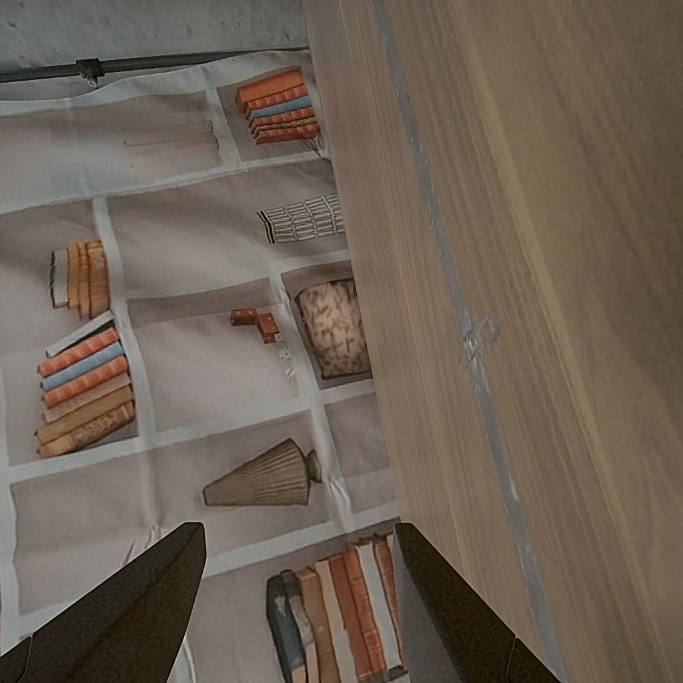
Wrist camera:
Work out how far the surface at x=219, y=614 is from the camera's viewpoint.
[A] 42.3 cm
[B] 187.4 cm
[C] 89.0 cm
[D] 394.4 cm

A

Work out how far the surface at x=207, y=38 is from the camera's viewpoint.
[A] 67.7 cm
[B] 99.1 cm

A

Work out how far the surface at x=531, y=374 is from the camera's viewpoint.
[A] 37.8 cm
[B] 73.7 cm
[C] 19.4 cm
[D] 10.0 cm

C

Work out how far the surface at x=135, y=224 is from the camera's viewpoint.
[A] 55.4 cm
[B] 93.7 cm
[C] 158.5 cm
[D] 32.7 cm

A

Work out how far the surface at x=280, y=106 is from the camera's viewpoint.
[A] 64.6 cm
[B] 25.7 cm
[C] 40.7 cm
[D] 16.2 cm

A

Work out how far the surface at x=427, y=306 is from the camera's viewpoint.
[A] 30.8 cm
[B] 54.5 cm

A

